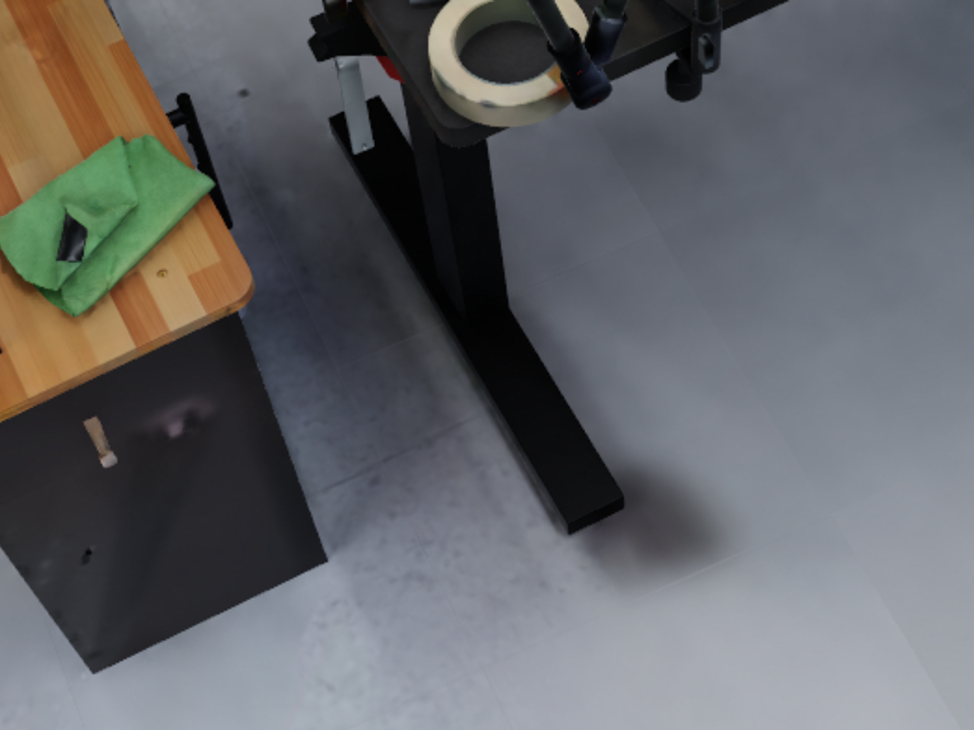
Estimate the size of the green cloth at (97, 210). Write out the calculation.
Physical span ~ 16.0 cm
Edge pixels: (27, 281), (163, 145)
Span in the image = sqrt((163 - 27)**2 + (281 - 145)**2) = 192 px
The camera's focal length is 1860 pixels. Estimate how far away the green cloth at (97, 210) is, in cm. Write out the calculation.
Distance = focal length * physical span / span in the image = 1860 * 16.0 / 192 = 155.0 cm
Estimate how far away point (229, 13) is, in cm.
232.5
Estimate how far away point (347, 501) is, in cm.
200.8
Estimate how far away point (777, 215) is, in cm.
211.0
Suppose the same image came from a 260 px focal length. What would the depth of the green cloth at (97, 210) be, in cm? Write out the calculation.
Distance = focal length * physical span / span in the image = 260 * 16.0 / 192 = 21.7 cm
